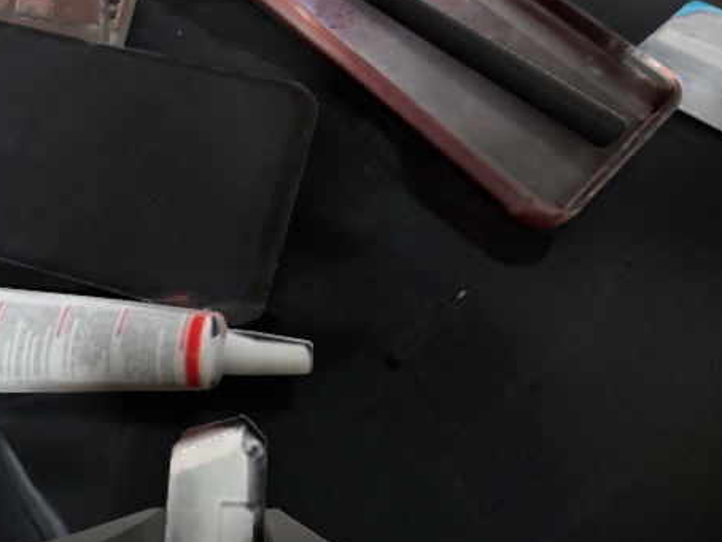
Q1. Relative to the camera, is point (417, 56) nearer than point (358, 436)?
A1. nope

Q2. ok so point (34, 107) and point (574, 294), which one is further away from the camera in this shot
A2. point (574, 294)

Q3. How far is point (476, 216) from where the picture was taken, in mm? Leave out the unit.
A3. 151

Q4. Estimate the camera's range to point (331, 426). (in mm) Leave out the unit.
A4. 120

